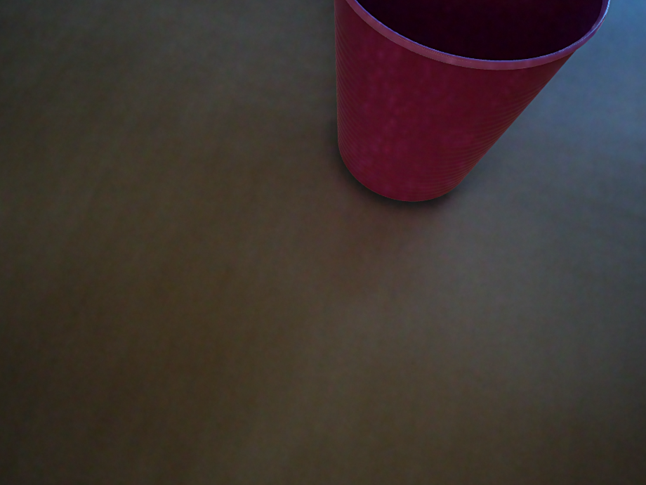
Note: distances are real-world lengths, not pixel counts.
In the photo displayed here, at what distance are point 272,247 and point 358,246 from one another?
0.105 feet

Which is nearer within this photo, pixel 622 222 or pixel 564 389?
pixel 564 389

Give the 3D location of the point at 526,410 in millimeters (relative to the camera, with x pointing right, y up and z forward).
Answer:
(66, -55, 169)

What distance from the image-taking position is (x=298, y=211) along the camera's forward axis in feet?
0.64

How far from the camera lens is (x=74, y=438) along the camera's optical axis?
154 mm

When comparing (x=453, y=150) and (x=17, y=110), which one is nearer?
(x=453, y=150)

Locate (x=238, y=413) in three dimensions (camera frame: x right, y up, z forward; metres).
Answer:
(-0.027, -0.054, 0.161)

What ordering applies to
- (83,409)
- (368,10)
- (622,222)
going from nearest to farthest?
(83,409) < (368,10) < (622,222)

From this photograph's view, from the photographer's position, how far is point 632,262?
198 mm

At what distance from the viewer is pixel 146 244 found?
18.4 centimetres

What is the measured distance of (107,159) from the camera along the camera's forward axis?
199 mm

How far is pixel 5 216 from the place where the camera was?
185mm

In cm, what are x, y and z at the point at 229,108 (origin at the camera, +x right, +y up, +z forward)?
(-3.9, 5.6, 21.6)

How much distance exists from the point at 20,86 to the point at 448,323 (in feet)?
0.64

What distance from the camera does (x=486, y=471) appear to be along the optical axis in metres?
0.16

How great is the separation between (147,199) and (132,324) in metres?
0.05

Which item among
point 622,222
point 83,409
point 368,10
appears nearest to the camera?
point 83,409

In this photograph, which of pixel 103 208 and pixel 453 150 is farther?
pixel 103 208

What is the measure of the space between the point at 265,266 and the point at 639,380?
13.4 centimetres

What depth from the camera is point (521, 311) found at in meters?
0.18

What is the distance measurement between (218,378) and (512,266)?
0.371 ft

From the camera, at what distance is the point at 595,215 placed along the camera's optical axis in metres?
0.21

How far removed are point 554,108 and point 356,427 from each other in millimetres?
164
